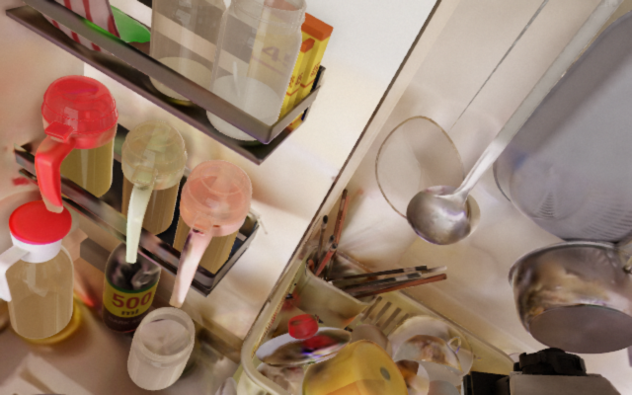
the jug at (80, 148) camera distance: 46.9 cm
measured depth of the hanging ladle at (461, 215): 52.3 cm
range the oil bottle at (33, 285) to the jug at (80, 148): 21.3 cm
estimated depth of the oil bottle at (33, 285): 54.1 cm
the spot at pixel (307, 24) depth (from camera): 35.7 cm
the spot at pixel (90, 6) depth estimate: 35.4 cm
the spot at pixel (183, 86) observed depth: 36.1 cm
